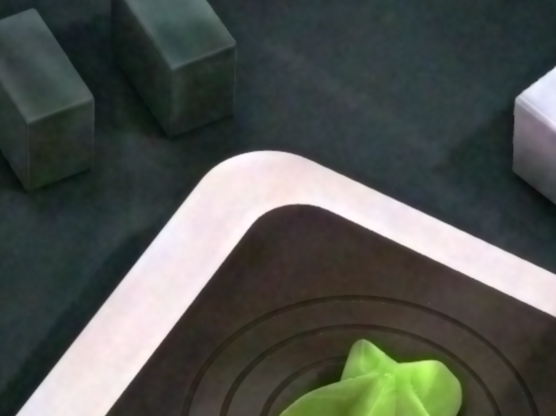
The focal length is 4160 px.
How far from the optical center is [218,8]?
1.16 m

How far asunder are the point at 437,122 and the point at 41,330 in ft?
0.42

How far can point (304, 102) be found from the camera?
113.6cm

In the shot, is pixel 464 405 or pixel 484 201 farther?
pixel 484 201

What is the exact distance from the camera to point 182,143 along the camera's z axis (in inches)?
44.28

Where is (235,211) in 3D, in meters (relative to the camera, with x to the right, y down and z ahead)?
(-0.011, 0.001, 1.067)

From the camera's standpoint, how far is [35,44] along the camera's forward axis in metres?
1.11

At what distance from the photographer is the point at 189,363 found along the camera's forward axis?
40.75 inches

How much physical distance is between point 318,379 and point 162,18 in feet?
0.43

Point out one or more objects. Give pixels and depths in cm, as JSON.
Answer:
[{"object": "dark rectangular block", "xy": [174, 78], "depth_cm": 110.6}]

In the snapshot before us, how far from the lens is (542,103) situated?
109.5cm

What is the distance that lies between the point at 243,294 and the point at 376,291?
3.4 centimetres

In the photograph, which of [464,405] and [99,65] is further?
[99,65]

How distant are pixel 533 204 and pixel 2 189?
0.14m

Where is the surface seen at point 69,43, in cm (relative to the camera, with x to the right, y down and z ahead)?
(-5.8, -4.6, 114.6)

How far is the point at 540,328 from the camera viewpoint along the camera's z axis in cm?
104.7

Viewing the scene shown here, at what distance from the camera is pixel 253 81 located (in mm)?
1140
